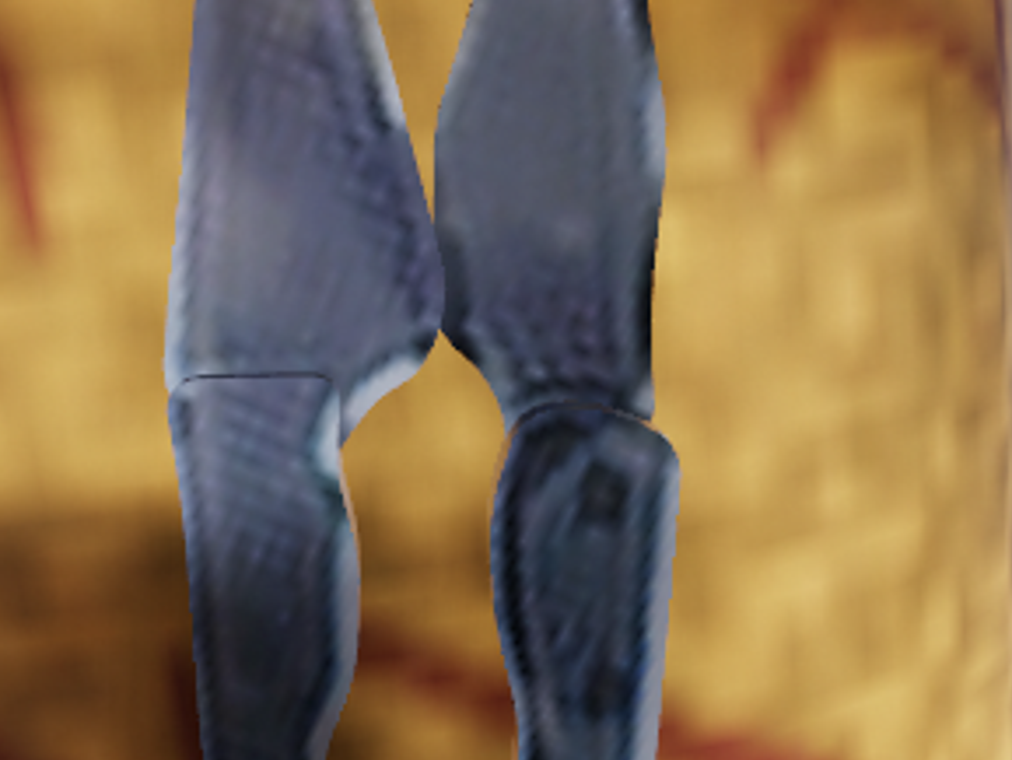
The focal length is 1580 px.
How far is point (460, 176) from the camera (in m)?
0.086
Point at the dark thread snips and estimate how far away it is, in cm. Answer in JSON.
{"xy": [313, 246], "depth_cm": 8.6}
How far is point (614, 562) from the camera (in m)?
0.090
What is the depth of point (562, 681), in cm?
9.2
